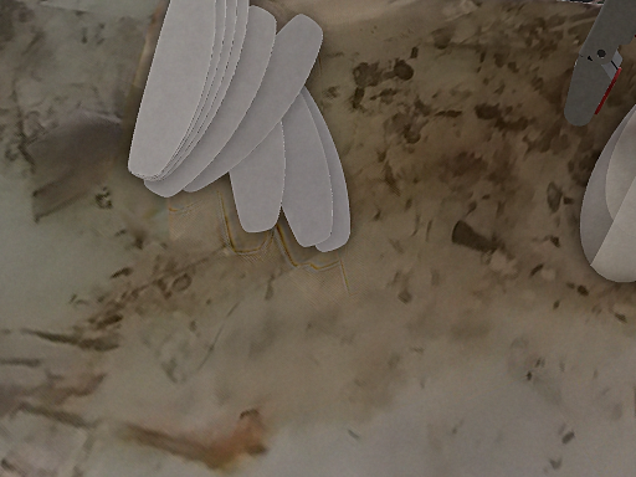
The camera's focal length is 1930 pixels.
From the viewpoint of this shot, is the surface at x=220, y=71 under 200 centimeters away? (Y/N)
Y
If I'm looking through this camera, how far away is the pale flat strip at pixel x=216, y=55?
Around 133 centimeters.
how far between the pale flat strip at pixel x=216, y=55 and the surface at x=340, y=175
Around 12 centimeters, point to point.
